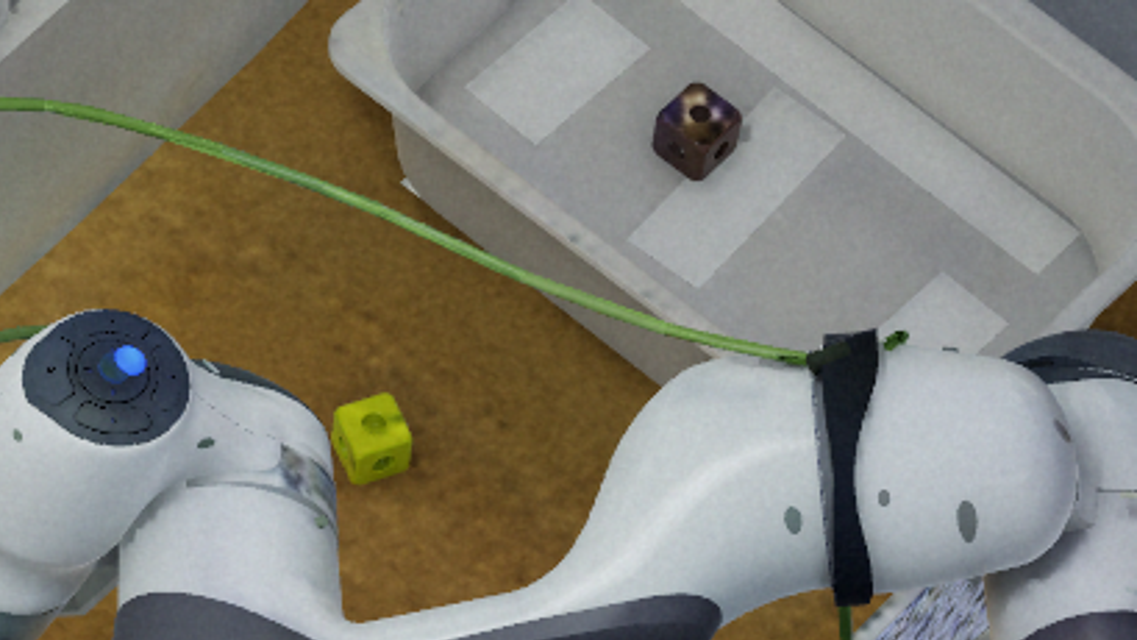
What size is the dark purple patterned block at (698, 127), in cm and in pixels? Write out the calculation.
Actual size ≈ 4.8 cm
Endpoints: (670, 166), (722, 97)
Apparent size = √((722 − 670)² + (166 − 97)²) = 86 px
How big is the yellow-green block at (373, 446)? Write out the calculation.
Actual size ≈ 4.4 cm
Endpoints: (359, 401), (384, 478)
Apparent size = √((384 − 359)² + (478 − 401)²) = 81 px
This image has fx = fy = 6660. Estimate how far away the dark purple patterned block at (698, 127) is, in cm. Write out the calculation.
Distance from the camera = focal length × actual size / apparent size = 6660 × 4.8 / 86 = 371.7 cm
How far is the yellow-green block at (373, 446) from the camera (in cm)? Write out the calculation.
Distance from the camera = focal length × actual size / apparent size = 6660 × 4.4 / 81 = 361.8 cm
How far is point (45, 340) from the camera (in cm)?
285.0
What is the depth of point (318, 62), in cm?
367.5
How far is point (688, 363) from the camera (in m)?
3.530
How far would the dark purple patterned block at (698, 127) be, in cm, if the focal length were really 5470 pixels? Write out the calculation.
Distance from the camera = focal length × actual size / apparent size = 5470 × 4.8 / 86 = 305.3 cm
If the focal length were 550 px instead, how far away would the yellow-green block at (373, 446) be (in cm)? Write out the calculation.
Distance from the camera = focal length × actual size / apparent size = 550 × 4.4 / 81 = 29.9 cm
